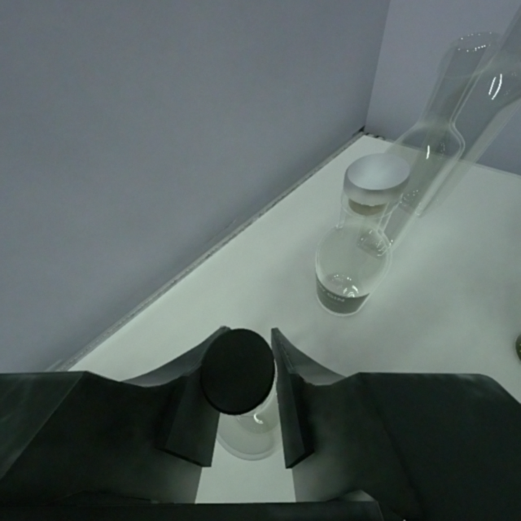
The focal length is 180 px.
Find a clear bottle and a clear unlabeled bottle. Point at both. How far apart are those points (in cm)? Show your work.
Clear bottle: pixel (342, 284), depth: about 18.7 cm
Clear unlabeled bottle: pixel (434, 150), depth: about 16.7 cm
Offset across the image: about 14.6 cm
Depth offset = 18.7 - 16.7 = 2.0 cm
Total distance = sqrt(offset across the image^2 + depth offset^2) = sqrt(14.6^2 + 2.0^2) = 14.7 cm
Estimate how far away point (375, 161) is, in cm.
11.6
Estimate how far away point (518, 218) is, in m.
0.295
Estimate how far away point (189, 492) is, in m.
0.071
